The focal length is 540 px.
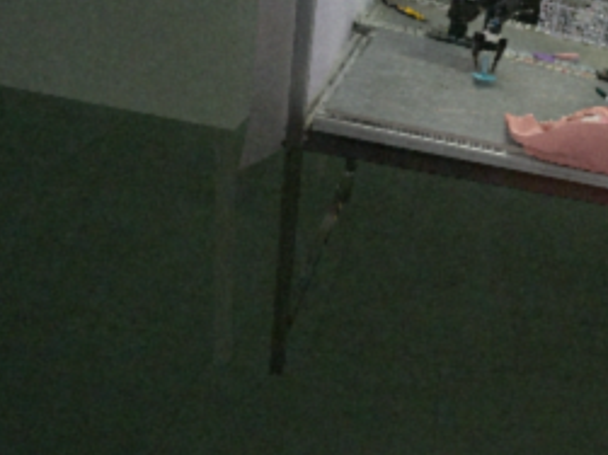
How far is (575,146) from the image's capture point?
103.2 cm

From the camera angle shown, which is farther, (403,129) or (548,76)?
(548,76)

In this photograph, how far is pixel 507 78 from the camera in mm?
1498

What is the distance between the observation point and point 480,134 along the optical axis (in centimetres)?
115.5

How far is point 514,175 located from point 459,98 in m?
0.271

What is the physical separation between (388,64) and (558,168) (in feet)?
1.909

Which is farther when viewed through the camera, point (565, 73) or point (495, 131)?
point (565, 73)

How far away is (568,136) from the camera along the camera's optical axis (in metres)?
1.025

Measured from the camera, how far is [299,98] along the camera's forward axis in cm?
114.5

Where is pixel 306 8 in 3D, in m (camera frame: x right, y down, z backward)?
(0.002, -0.400, -1.042)

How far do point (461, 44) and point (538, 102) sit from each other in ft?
1.476

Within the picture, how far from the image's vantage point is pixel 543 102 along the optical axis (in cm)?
137.0

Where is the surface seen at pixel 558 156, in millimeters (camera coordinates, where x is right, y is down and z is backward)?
(514, -148, -1058)

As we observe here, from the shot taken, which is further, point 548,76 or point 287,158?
point 548,76

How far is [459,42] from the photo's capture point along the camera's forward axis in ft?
5.599

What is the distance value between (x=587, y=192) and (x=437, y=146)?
374mm

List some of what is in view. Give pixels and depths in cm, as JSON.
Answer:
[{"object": "pink sweatshirt", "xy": [597, 144], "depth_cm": 101.4}]

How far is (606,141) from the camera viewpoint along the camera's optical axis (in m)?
1.005
